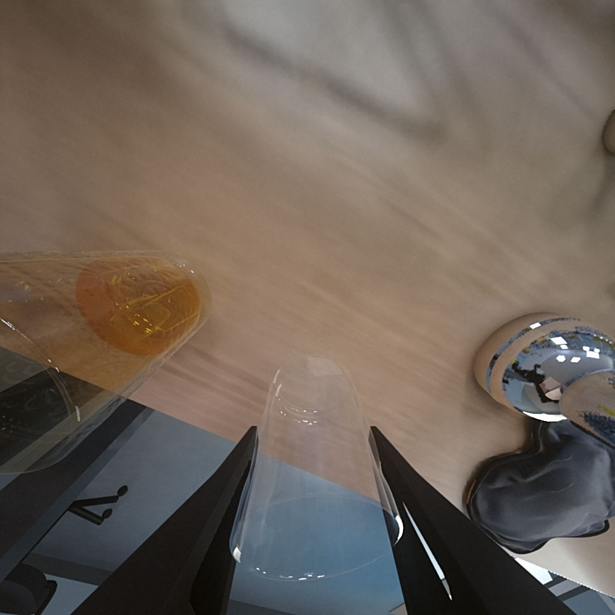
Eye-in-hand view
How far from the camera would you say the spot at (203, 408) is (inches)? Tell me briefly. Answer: Maybe 7.8 in.
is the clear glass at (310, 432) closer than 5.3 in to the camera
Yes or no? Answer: yes
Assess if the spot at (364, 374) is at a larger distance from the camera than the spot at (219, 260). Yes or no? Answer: yes
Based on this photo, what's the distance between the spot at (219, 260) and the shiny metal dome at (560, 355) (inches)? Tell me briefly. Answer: About 9.7 in.
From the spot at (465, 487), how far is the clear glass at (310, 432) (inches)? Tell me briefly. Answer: About 11.3 in apart.
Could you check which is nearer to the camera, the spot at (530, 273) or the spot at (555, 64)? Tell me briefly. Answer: the spot at (555, 64)
